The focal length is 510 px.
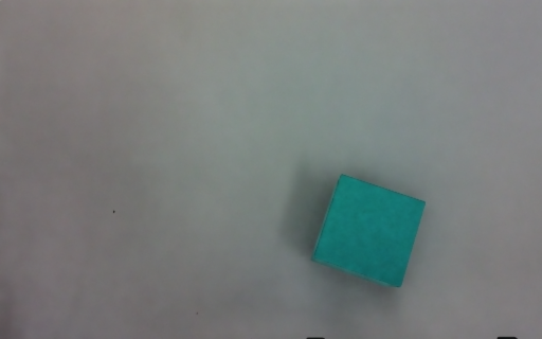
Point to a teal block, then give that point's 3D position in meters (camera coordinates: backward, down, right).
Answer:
[371, 246], at (-0.224, 0.034, 0.044)

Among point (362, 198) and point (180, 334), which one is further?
point (180, 334)

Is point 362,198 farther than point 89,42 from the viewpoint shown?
No

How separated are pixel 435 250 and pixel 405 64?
0.103 meters

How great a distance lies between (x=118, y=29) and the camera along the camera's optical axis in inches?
11.60

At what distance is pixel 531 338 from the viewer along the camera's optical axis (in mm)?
251

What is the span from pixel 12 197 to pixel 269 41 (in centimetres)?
16.5

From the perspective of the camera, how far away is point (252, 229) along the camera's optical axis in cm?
26.7

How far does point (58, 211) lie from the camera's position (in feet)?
0.896

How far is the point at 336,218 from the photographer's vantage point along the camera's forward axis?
0.745 ft

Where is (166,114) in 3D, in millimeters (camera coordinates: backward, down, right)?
(-282, -30, -58)

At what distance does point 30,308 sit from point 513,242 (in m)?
0.252

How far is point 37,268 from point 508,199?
0.249m

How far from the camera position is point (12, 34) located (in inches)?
11.67

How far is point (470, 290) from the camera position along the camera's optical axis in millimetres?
256

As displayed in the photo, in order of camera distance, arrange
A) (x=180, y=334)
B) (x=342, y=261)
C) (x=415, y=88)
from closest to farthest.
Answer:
(x=342, y=261) → (x=180, y=334) → (x=415, y=88)

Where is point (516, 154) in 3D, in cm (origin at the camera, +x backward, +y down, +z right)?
(-27.0, -0.8, 13.0)

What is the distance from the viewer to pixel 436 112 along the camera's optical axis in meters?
0.277
